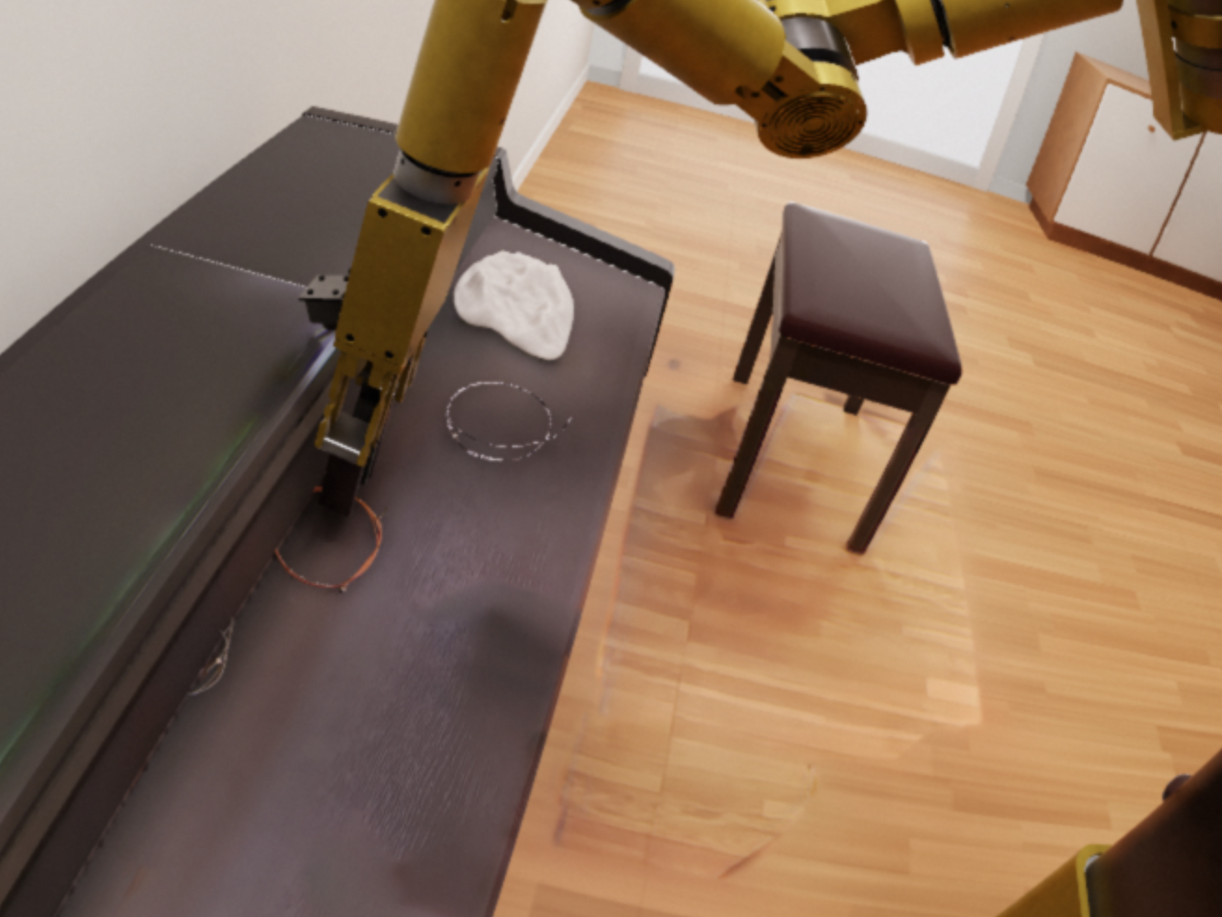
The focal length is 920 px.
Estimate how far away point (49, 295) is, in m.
0.683
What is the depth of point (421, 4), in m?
1.430
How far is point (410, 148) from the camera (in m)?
0.431
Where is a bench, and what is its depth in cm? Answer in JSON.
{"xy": [846, 332], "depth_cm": 147.5}
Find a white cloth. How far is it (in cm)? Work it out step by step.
Position in the image: (513, 302)
Edges: (465, 271), (571, 324)
Size in pixels = √((571 - 465)² + (324 - 271)²) = 119 px
Actual size ≈ 11.0 cm
Distance from the camera = focal length · actual size / size in pixels = 920 · 11.0 / 119 = 85.0 cm
